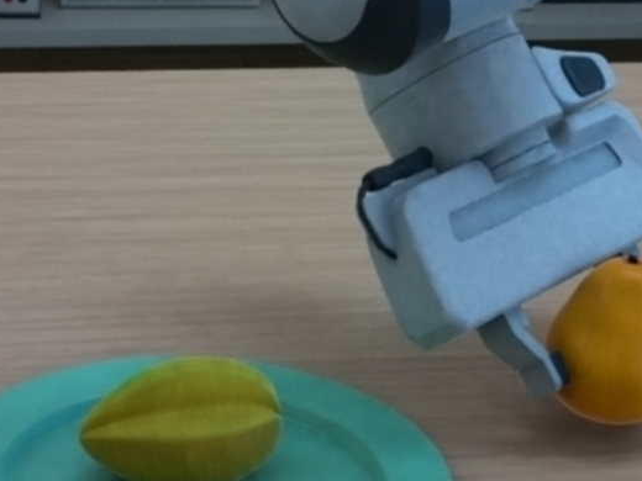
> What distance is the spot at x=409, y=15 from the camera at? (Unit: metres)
1.18
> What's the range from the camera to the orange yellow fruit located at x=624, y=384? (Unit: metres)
1.29
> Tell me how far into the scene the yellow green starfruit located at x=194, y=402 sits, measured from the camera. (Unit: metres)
1.23
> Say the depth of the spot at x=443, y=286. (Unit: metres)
1.25
